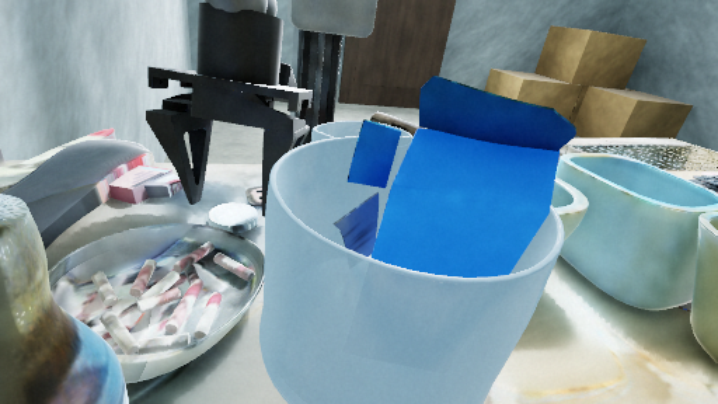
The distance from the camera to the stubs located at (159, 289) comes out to 21.0 centimeters.
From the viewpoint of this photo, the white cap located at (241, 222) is 29.6 centimeters away.
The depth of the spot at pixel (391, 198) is 14.1 centimeters.
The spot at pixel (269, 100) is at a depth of 30.3 centimeters.
